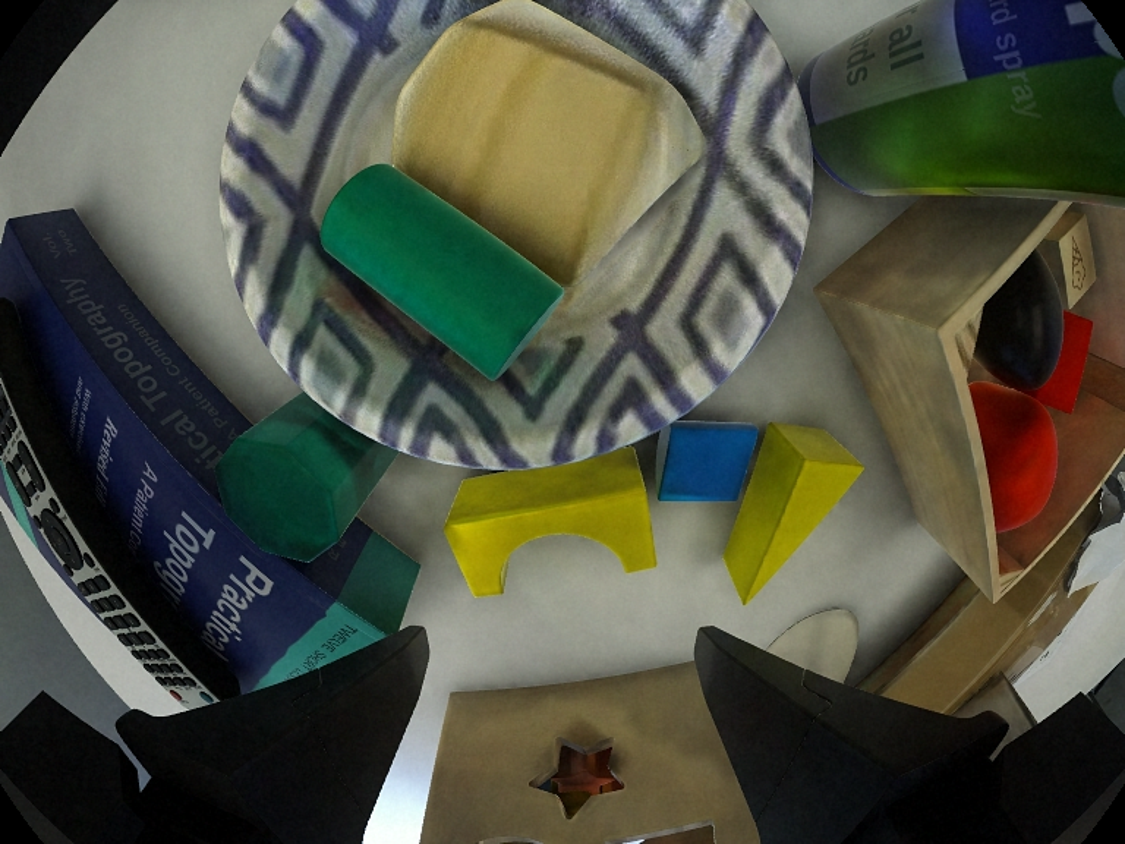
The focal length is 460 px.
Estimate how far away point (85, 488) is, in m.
0.108
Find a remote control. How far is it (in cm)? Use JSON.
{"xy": [154, 642], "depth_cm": 11.9}
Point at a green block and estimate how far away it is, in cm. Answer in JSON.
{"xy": [400, 241], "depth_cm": 9.7}
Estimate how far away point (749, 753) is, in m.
0.072
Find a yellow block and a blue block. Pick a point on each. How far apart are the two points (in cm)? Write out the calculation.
Yellow block: at (516, 500), depth ≈ 13.6 cm
Blue block: at (718, 474), depth ≈ 14.2 cm
Offset in the image plane ≈ 6.4 cm
Depth offset = 14.2 - 13.6 = 0.6 cm
Distance = √(offset in the image plane² + depth offset²) = √(6.4² + 0.6²) = 6.4 cm
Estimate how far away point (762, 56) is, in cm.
7.4
